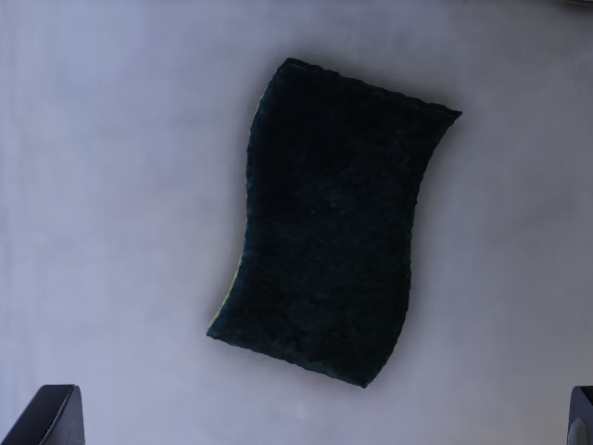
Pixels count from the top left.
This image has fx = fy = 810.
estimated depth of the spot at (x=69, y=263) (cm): 33
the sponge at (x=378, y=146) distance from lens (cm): 30
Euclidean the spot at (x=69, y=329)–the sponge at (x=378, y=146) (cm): 15
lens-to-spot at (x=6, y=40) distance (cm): 31
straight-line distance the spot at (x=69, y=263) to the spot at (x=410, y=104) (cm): 15
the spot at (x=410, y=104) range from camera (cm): 30
